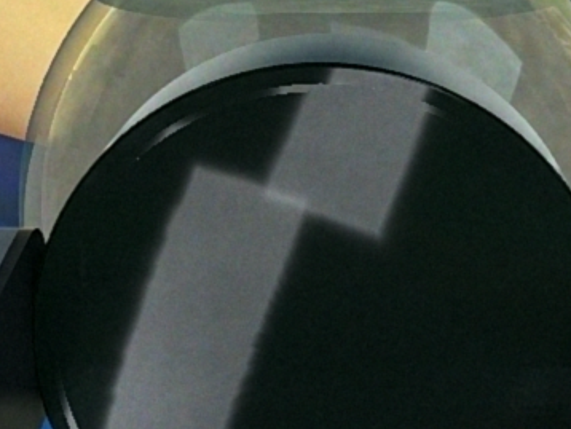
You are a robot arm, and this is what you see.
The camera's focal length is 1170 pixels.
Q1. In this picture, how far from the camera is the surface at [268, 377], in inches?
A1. 5.2 in

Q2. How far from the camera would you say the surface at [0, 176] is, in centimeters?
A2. 28.1 cm

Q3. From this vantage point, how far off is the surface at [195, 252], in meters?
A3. 0.127 m

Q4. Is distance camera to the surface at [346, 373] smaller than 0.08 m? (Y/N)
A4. N

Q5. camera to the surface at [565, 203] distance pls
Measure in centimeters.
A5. 12.2 cm

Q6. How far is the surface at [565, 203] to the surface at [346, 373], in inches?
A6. 1.2 in

